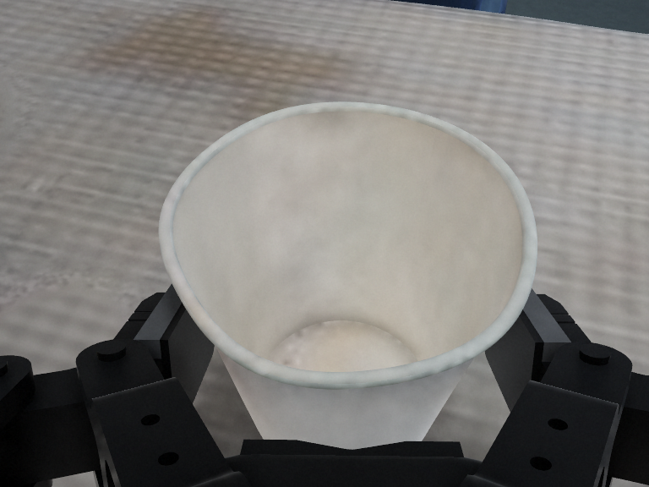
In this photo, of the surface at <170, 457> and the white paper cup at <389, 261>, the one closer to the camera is the surface at <170, 457>.
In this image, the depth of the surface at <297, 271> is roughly 0.181 m.
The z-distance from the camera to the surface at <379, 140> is 0.153 m.
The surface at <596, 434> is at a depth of 0.079 m.
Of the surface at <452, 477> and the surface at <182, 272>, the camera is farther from the surface at <182, 272>.
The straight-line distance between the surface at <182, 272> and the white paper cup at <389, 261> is 0.077 m.
